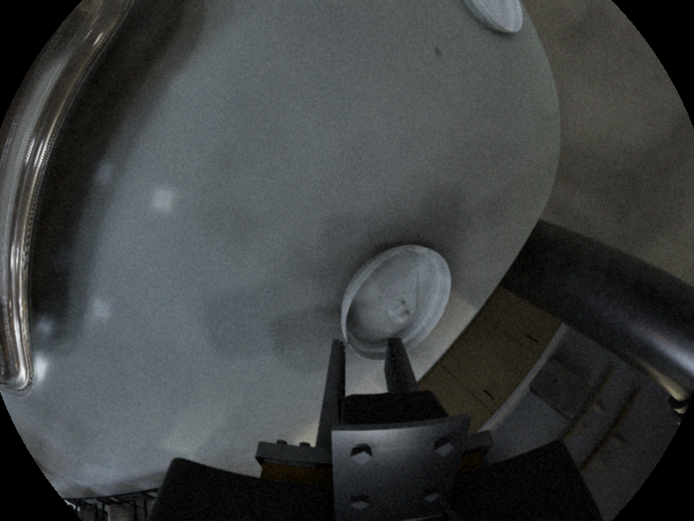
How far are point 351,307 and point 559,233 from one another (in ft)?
1.263

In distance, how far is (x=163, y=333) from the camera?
12.5cm

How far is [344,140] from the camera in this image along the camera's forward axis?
134 millimetres

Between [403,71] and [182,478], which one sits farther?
[403,71]

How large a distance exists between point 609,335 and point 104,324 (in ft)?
1.792

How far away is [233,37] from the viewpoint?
0.086 meters

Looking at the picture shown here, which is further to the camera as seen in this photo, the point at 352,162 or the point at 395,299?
the point at 395,299

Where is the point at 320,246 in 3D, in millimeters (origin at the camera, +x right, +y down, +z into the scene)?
(-16, -8, 152)

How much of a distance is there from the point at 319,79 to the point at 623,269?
434mm

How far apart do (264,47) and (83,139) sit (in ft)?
0.349

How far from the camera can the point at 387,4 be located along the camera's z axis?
0.105m

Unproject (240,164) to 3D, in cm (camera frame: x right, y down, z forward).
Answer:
(-5.4, -4.9, 11.5)

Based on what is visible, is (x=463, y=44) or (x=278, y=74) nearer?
(x=278, y=74)

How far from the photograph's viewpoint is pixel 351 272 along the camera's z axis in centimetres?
16.9

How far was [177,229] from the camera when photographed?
11.2 centimetres

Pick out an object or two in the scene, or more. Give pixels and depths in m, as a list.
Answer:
- white cup lid [412, 298]: 0.201 m

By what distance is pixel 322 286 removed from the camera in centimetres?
16.3

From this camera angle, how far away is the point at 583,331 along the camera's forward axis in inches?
10.67
